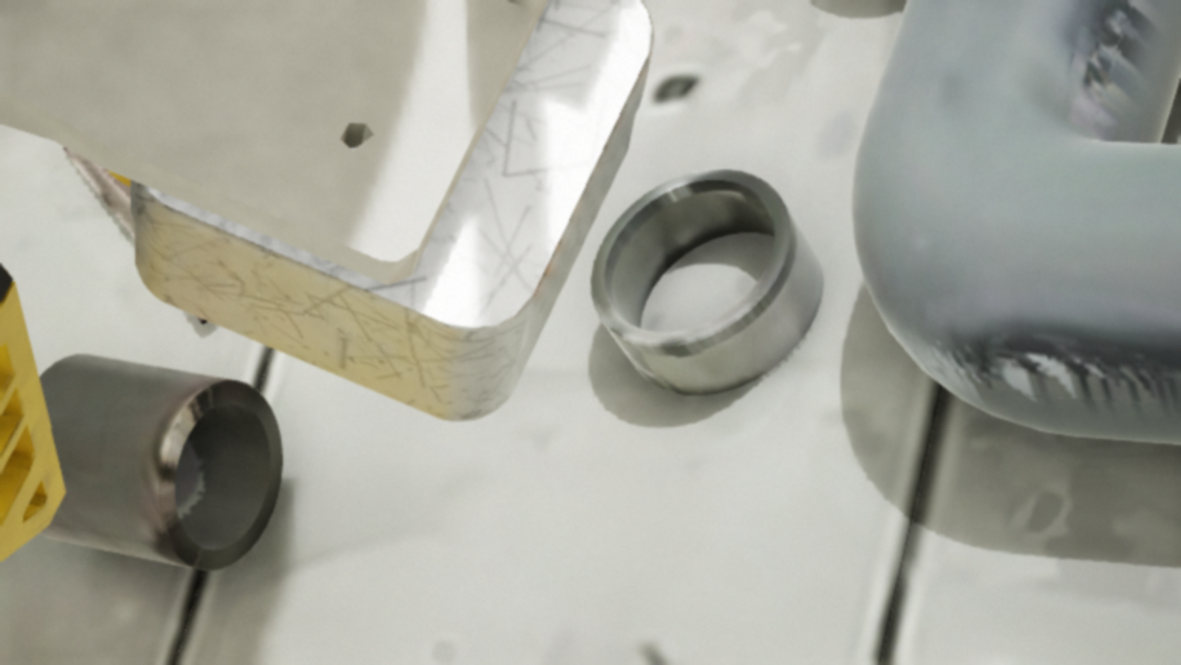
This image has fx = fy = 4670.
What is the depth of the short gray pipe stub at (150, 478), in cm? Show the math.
Physical size: about 2.4 cm
Endpoints: (137, 556), (171, 368)
Size in the image = sqrt((171 - 137)^2 + (556 - 368)^2) = 191 px
Depth = focal length * physical size / size in the image = 4670 * 2.4 / 191 = 58.7 cm
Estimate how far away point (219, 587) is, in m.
0.600
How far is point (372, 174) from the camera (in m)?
0.441
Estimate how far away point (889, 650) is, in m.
0.550
